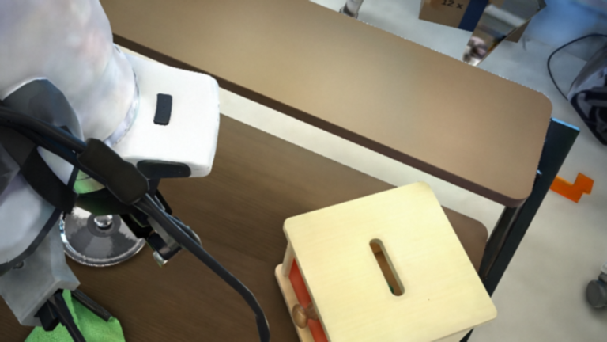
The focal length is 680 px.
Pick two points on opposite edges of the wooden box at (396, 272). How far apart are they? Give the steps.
Actual span: about 18.7 cm
Endpoints: (286, 304), (466, 253)
Apparent span = sqrt((466 - 286)^2 + (304 - 253)^2) = 187 px
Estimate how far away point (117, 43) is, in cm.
69.6
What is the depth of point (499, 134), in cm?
68.3
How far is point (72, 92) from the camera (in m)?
0.335
